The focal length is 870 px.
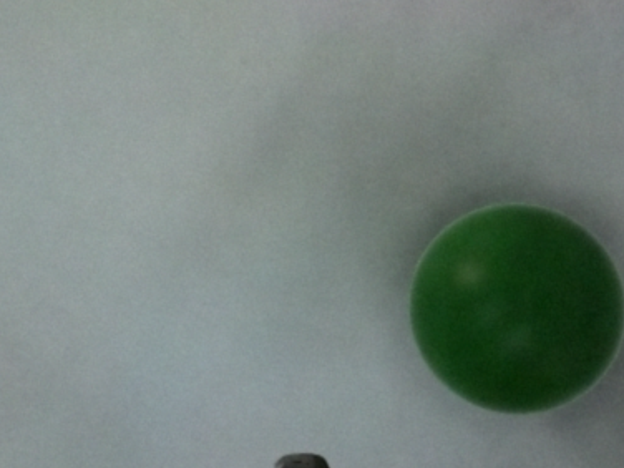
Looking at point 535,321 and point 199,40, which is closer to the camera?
point 535,321

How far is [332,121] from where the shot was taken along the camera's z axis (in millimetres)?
202

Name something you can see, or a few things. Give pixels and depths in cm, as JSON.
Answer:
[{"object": "green ball", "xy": [528, 326], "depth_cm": 16.0}]

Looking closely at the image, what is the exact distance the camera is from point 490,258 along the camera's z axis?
0.165m

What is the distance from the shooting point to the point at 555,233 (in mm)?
167

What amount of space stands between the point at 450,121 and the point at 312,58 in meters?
0.035

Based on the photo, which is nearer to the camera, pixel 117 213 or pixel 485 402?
pixel 485 402

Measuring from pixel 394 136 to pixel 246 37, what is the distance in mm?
41

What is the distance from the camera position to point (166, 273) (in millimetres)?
204

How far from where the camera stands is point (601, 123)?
202 millimetres

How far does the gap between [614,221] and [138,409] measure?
0.120m

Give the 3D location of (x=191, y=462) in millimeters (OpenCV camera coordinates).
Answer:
(-28, 54, 206)

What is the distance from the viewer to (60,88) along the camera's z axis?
0.660ft

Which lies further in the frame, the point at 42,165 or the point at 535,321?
the point at 42,165

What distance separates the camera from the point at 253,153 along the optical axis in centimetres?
20.2

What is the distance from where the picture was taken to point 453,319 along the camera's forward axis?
0.166 m

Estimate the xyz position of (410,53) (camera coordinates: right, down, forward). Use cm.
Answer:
(2.3, -4.2, 20.1)

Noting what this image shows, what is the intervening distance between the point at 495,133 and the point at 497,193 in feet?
0.046
